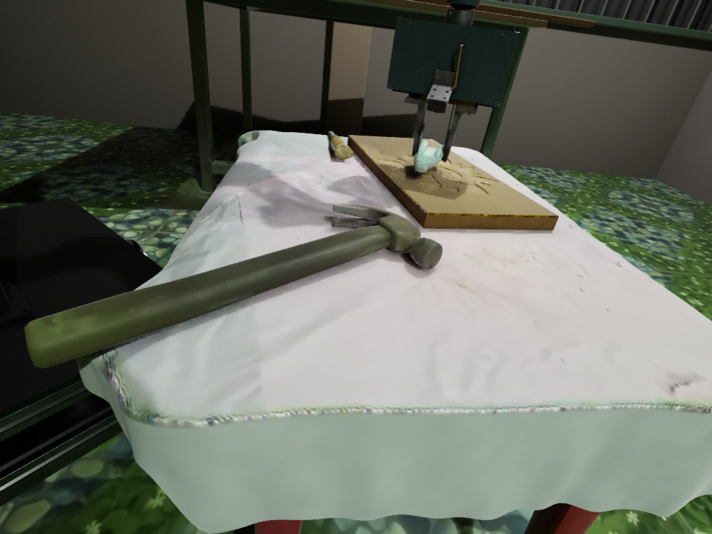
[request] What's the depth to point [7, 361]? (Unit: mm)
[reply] 467
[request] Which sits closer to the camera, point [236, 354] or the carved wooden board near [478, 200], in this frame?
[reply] point [236, 354]
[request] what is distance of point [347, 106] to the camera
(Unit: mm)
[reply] 2371
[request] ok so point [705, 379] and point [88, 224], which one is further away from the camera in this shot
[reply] point [88, 224]
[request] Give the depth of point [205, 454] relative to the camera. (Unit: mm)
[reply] 217
